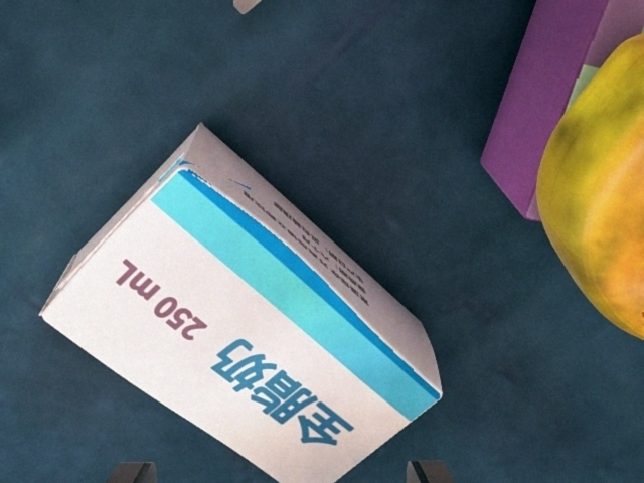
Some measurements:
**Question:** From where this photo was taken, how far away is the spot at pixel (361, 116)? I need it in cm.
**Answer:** 22.2 cm

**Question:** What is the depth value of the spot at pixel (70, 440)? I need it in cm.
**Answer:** 26.9 cm

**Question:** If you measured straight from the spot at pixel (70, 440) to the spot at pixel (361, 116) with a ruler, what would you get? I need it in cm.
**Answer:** 16.3 cm

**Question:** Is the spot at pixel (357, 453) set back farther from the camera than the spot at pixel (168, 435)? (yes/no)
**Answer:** no

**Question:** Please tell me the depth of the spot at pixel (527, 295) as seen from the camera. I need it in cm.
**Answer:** 25.3 cm

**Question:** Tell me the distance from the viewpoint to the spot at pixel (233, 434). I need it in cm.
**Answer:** 22.0 cm

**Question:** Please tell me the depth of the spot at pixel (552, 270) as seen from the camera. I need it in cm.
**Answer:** 24.9 cm

